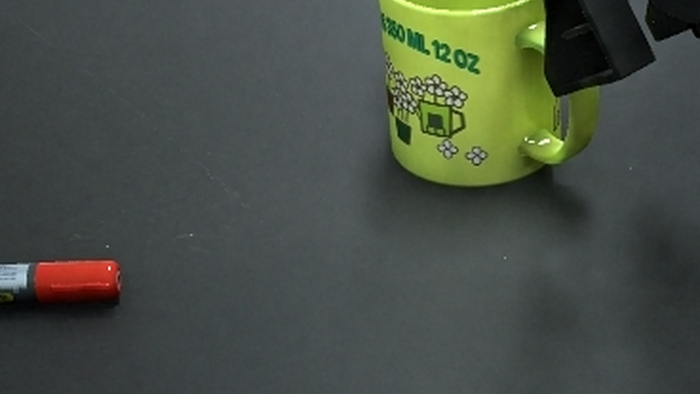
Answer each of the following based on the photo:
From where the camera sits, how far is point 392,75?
95.9cm

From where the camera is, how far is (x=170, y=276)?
923 millimetres

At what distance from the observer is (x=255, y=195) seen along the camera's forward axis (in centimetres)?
97.5

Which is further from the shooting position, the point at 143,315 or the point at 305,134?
the point at 305,134

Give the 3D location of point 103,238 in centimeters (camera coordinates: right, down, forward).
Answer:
(-11.5, 2.0, 95.3)

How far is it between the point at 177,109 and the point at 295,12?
0.116 m

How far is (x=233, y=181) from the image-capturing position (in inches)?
38.86

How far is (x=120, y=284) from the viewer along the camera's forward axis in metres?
0.911

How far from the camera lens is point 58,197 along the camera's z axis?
98.7 centimetres

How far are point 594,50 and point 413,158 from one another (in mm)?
156

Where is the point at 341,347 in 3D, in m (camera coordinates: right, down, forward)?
(-0.004, 0.065, 0.868)

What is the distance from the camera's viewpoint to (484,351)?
2.813ft

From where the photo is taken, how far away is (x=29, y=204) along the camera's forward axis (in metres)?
0.984

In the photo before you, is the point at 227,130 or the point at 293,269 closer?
the point at 293,269

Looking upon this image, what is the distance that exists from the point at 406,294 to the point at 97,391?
14.2 cm

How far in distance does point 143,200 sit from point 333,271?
0.379ft

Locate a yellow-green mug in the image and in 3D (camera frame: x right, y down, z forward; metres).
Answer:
(470, 96), at (0.056, -0.047, 0.936)
